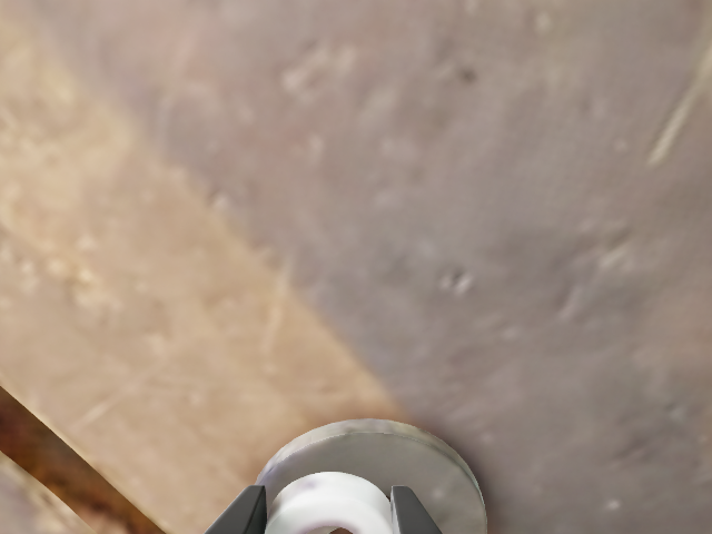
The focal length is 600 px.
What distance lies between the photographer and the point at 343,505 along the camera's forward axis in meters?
0.10

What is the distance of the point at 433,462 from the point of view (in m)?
0.13

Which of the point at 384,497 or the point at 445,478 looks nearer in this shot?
the point at 384,497

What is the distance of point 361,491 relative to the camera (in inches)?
3.89

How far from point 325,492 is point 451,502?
0.04m

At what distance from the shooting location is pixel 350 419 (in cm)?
12.9

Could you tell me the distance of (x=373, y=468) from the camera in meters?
0.13

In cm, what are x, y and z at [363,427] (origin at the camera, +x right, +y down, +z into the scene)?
(0.2, 3.4, 12.6)

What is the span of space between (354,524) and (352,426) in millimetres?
30

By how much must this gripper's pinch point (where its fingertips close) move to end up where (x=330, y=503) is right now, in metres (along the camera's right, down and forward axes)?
(0.001, -0.005, -0.009)

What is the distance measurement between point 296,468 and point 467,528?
0.04 m

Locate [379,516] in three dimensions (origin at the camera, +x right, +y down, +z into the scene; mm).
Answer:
(4, 40, 97)

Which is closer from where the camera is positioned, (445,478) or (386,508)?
(386,508)

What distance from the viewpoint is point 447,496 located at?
0.428ft

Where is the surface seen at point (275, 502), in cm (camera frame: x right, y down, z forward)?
(-1.4, 4.0, 10.2)

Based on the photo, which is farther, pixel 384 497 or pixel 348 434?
pixel 348 434

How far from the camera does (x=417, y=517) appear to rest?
89 millimetres

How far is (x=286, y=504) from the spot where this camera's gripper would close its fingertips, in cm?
1.1

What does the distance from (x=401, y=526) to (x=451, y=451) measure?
4.7 cm

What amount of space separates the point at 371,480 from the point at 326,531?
0.56 inches

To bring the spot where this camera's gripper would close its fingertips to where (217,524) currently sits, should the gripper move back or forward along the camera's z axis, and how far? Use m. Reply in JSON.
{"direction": "back", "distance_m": 0.020}

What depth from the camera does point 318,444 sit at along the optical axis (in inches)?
4.93

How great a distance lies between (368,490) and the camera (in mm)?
100
